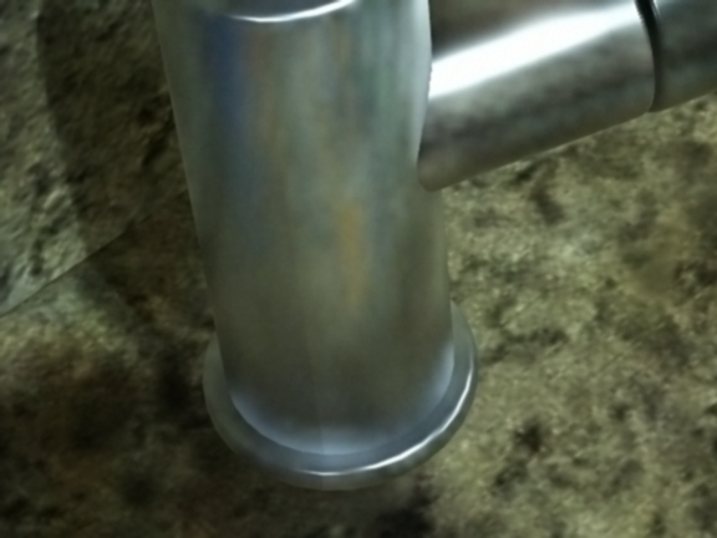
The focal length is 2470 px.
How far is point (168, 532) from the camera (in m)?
0.403
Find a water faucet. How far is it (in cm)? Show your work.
Location: (286, 380)
Edges: (200, 251), (444, 219)
Apparent size = sqrt((444 - 200)**2 + (251 - 219)**2) = 246 px
True size ~ 3.8 cm
Distance = focal length * true size / apparent size = 2470 * 3.8 / 246 = 38.2 cm
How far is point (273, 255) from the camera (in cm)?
36.6
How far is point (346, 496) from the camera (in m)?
0.407
